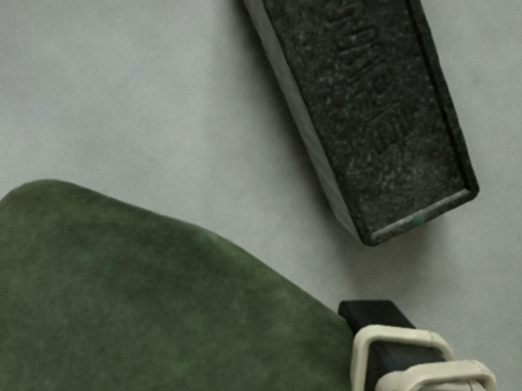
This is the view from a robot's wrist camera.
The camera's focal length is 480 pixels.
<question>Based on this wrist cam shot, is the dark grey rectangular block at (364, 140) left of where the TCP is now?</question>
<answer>no</answer>
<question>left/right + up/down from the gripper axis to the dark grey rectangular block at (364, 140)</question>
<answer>right: 60 mm; up: 23 mm</answer>
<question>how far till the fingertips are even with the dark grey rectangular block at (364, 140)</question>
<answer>105 mm</answer>
